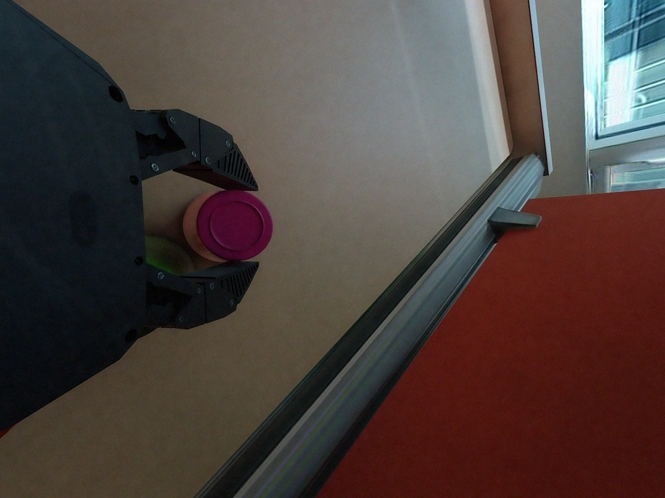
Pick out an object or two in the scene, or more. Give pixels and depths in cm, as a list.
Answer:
- pink plastic cup (226, 232): 16.4 cm

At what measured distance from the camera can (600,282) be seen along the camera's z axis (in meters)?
0.274

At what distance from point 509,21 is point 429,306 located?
62.4 cm

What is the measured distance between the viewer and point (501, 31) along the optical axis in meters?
0.480

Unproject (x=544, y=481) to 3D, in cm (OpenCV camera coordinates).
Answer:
(17.1, 18.7, 17.6)

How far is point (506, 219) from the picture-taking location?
0.431 m

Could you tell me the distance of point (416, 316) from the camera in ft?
1.133

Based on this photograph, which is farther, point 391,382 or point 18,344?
point 391,382

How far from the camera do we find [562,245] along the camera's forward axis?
34.4cm

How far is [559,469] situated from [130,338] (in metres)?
0.309

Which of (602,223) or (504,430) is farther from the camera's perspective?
(602,223)

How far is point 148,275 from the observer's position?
0.284ft

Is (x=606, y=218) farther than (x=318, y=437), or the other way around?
(x=606, y=218)

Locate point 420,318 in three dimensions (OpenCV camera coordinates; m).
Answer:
(0.140, 0.110, 0.348)

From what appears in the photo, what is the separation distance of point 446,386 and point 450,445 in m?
0.057

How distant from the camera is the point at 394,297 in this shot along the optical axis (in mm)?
380

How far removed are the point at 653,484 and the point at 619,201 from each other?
1.324ft

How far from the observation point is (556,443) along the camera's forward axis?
0.620ft
